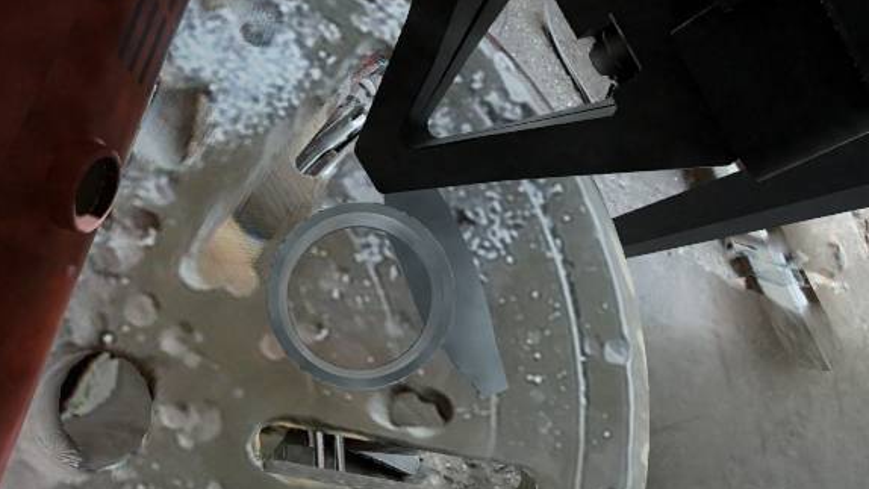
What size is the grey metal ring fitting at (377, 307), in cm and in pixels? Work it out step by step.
Actual size ≈ 3.9 cm
Edge pixels: (350, 201), (396, 382)
Apparent size = √((396 − 350)² + (382 − 201)²) = 187 px
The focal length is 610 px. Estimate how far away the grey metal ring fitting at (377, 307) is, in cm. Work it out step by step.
Depth = focal length × actual size ÷ apparent size = 610 × 3.9 ÷ 187 = 12.7 cm
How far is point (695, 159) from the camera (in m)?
0.091
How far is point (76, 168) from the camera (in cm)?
11.4
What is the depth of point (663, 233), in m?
0.633
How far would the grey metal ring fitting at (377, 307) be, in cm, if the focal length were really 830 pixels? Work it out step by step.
Depth = focal length × actual size ÷ apparent size = 830 × 3.9 ÷ 187 = 17.3 cm
